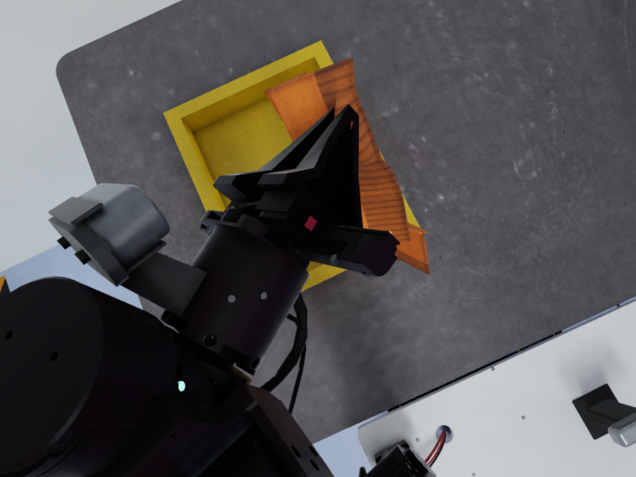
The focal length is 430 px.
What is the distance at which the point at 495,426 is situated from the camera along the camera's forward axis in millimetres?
645

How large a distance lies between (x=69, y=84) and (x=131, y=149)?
0.575 ft

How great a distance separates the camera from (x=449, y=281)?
68.7 cm

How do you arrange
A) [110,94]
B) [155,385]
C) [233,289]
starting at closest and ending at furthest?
[155,385], [233,289], [110,94]

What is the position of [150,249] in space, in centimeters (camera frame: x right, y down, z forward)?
(-6.9, 0.4, 18.0)

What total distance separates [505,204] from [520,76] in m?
0.231

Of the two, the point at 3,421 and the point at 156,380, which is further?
the point at 156,380

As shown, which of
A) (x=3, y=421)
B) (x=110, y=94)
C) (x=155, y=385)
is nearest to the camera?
(x=3, y=421)

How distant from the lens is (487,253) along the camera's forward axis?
2.267ft

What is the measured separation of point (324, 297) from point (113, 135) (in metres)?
0.466

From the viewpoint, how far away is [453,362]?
665 millimetres

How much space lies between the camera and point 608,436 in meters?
0.632

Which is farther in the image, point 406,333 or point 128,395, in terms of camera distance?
point 406,333

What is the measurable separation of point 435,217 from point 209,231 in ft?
1.632

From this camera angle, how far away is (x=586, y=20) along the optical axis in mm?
751

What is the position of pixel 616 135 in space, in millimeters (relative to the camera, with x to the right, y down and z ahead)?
(494, -171, 713)

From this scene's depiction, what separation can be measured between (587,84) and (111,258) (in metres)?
0.826

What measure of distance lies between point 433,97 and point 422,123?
0.050 metres

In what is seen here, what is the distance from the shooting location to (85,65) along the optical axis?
79.0cm

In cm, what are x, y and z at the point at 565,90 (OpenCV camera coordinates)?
(42.1, -25.1, 73.1)

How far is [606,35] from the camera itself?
0.744 metres

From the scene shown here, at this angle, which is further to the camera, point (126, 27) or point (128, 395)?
point (126, 27)

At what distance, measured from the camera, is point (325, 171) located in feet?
0.783
